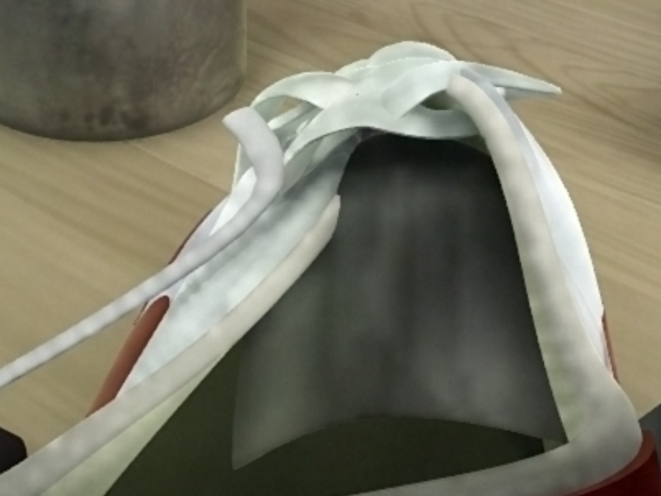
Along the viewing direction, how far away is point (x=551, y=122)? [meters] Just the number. 0.324
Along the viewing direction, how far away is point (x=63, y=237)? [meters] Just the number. 0.260
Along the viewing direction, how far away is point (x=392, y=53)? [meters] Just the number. 0.129
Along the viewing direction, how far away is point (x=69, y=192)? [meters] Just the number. 0.276
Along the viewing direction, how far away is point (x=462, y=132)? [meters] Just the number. 0.110
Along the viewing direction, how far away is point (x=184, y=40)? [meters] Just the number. 0.288
